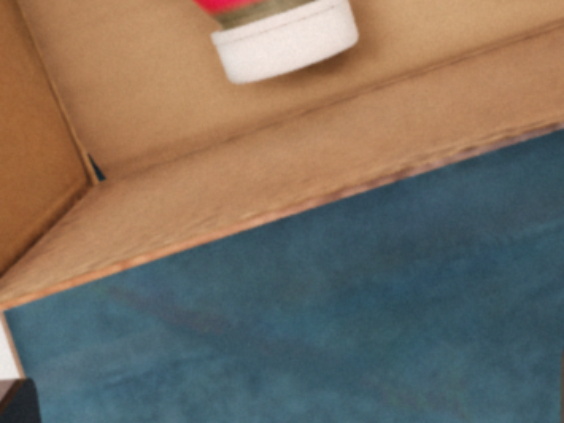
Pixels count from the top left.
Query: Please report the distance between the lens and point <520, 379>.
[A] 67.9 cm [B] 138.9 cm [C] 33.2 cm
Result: [C]
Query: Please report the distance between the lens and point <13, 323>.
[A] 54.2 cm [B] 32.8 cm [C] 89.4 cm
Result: [B]
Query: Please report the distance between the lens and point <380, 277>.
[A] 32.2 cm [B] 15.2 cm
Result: [A]
